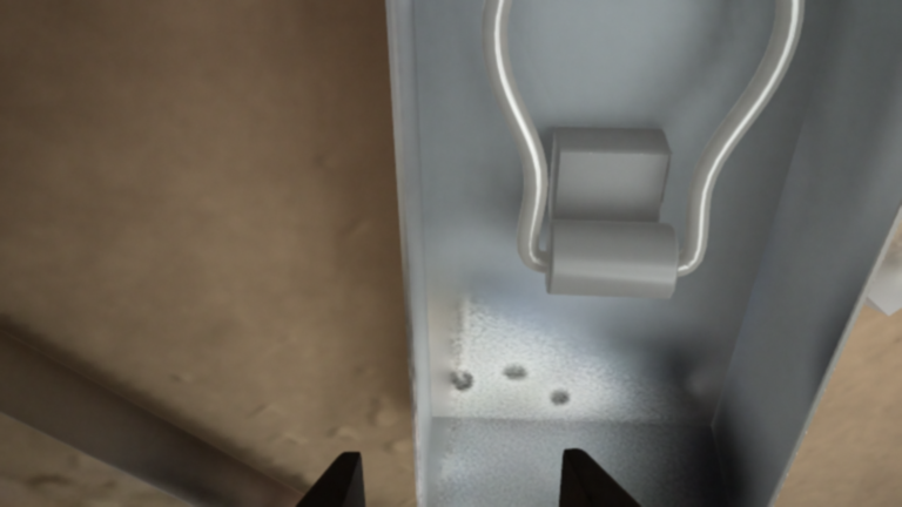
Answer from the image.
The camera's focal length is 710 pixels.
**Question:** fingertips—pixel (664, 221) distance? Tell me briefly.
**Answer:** 0.113 metres.

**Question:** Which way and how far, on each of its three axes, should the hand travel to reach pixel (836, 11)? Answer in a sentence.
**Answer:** I'd say 0.087 metres right, 0.061 metres up and 0.083 metres forward.

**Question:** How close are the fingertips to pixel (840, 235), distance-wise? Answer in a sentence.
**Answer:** It's 0.103 metres.

